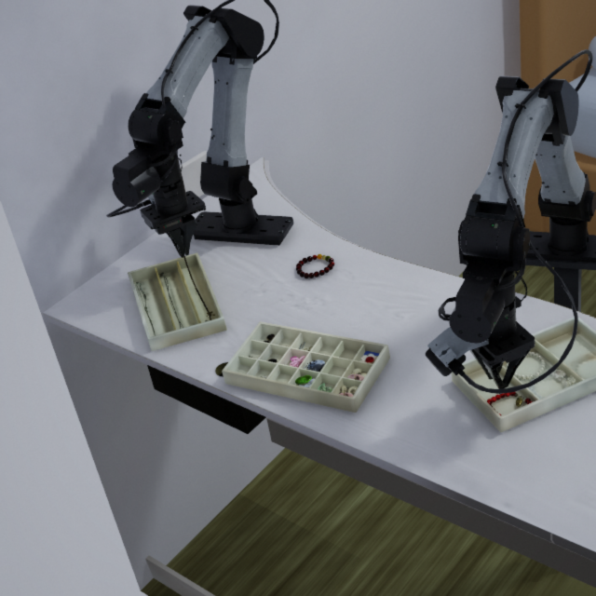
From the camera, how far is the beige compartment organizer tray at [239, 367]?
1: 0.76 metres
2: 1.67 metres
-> 2: 1.67 metres
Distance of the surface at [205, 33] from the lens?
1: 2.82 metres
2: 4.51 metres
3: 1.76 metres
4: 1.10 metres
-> 3: 1.76 metres
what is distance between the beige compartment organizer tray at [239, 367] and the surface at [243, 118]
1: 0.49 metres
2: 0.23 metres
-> 1: 0.49 metres
